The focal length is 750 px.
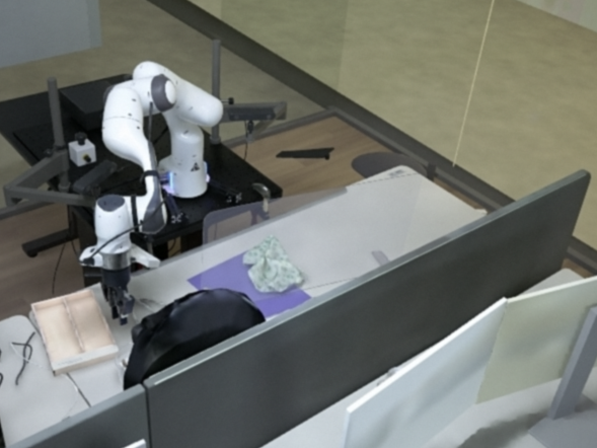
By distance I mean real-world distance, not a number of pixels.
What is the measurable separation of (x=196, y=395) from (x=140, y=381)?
145mm

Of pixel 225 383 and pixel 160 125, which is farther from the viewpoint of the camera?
pixel 160 125

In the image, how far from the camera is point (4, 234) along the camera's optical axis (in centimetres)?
366.2

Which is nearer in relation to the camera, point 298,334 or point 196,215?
point 298,334

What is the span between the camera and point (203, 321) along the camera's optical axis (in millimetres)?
1614

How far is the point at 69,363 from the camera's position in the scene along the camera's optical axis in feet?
6.685

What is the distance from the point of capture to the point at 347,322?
1.877m

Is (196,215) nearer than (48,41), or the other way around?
(196,215)

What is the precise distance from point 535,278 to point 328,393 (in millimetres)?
910

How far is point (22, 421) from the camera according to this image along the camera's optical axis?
190.6 cm

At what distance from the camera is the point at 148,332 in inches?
64.93

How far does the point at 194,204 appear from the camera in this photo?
104.34 inches

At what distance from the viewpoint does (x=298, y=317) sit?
5.676ft

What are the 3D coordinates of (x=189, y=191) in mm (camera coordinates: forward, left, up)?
(2632, 385, 116)

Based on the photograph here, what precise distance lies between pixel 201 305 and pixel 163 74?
0.852 meters

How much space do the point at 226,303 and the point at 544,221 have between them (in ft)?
3.761

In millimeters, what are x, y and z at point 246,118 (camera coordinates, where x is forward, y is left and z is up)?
(2689, 186, 381)
